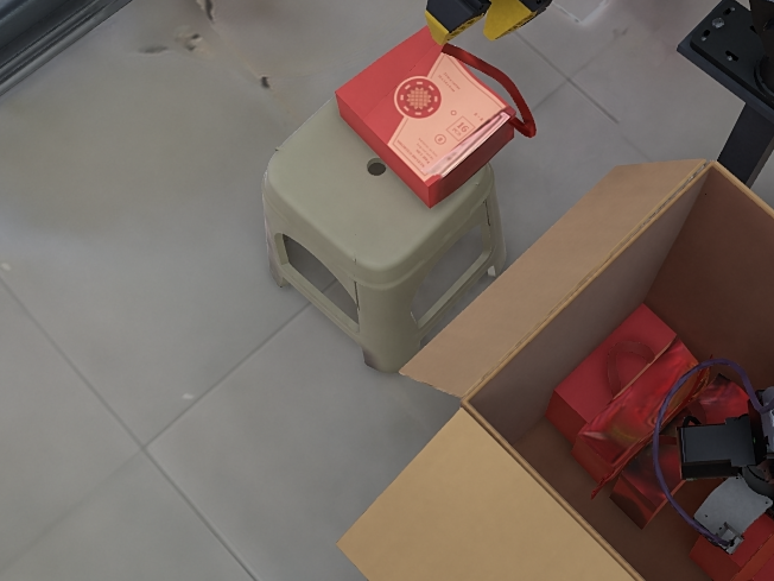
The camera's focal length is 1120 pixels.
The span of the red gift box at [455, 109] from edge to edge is 0.6 feet.
